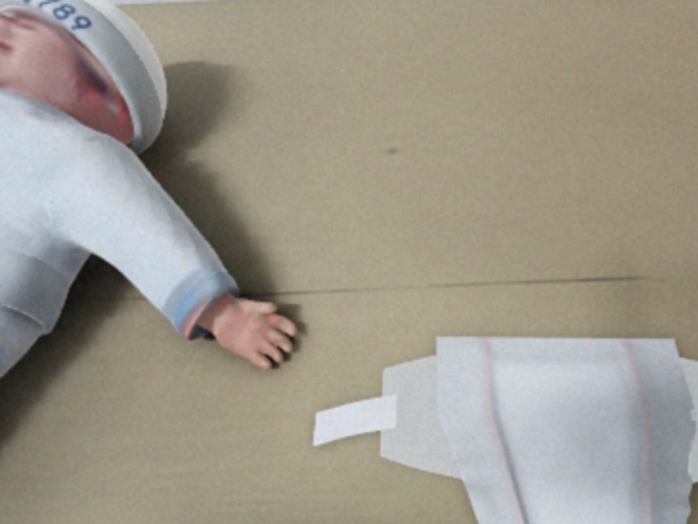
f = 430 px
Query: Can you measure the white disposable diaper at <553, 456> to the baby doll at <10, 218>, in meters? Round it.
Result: about 0.36 m
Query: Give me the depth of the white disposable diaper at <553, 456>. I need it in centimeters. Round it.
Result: about 24 cm
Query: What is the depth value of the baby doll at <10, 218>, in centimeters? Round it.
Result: about 30 cm
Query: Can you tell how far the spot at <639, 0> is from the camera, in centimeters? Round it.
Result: about 49 cm
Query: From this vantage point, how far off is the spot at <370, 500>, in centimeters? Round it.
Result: about 24 cm
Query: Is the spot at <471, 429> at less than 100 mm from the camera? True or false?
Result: false
